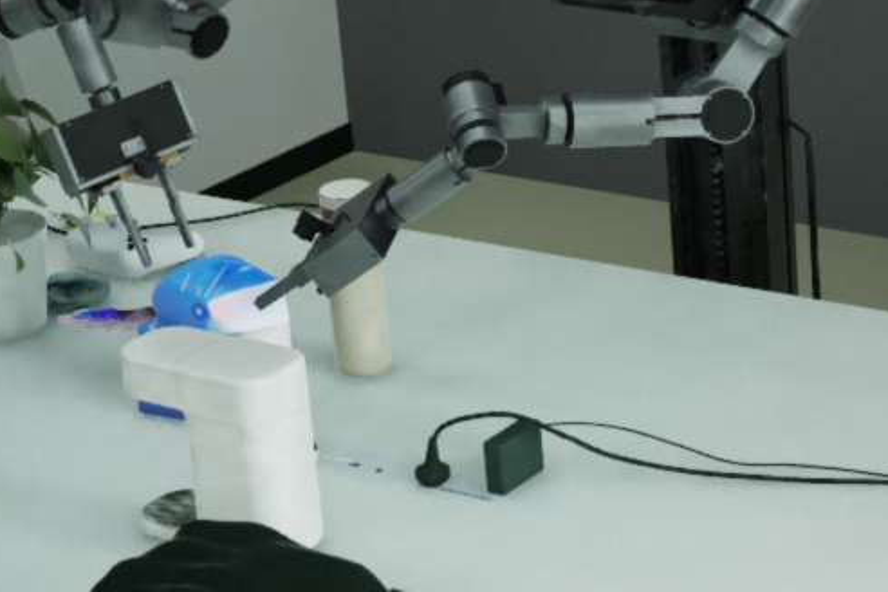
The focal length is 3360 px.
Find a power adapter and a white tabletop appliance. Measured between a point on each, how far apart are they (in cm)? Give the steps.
Power adapter: at (526, 453), depth ~ 351.9 cm
White tabletop appliance: at (264, 434), depth ~ 333.6 cm
Gap across the image ~ 26.7 cm
Depth gap = 351.9 - 333.6 = 18.3 cm
Total distance = sqrt(gap across the image**2 + depth gap**2) = sqrt(26.7**2 + 18.3**2) = 32.4 cm
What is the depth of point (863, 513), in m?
3.390
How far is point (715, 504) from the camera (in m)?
3.440
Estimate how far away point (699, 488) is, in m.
3.480
